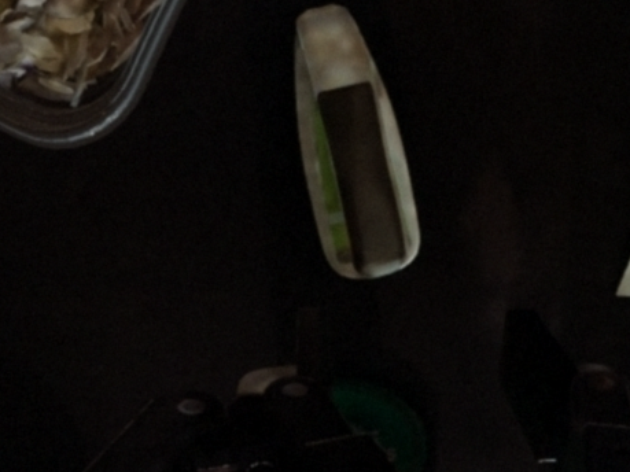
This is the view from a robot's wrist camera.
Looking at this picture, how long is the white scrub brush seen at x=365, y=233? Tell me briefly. About 3.8 inches.
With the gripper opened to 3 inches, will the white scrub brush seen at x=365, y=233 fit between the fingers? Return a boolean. true
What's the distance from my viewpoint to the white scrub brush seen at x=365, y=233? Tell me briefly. About 8.6 inches.
